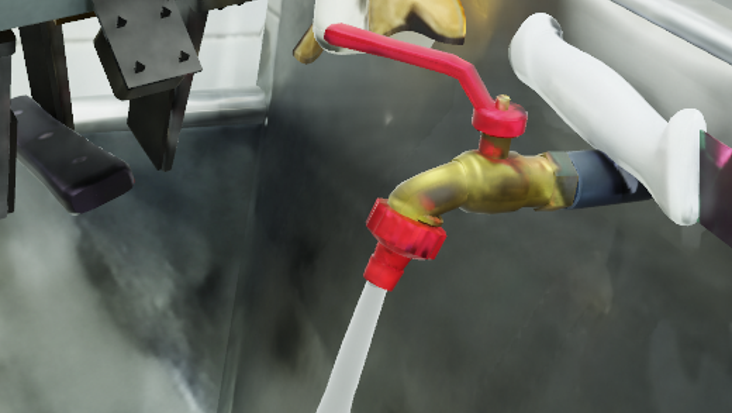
Range to the black handled knife at (75, 183) in mm? Answer: 497 mm
If you measured from the camera, would pixel (34, 361) or the brass tap at (515, 186) be closer? Answer: the brass tap at (515, 186)
Pixel (0, 59) or pixel (710, 68), farther from camera? Answer: pixel (710, 68)
